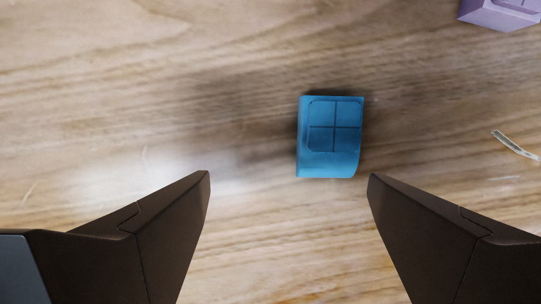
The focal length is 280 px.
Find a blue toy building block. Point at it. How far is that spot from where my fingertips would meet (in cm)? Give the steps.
Where the fingertips would meet: pixel (288, 184), depth ≈ 11.1 cm
Blue toy building block: pixel (333, 158), depth ≈ 14.9 cm
Ahead = object depth - fingertip depth = 14.9 - 11.1 = 3.8 cm
Right of the fingertips ≈ 2.6 cm
Down from the fingertips ≈ -0.9 cm
Straight-line distance = √(ahead² + right² + down²) = √(3.8² + 2.6² + (-0.9)²) = 4.7 cm
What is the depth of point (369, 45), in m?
0.16
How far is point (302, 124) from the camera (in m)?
0.14
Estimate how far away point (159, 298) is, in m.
0.07
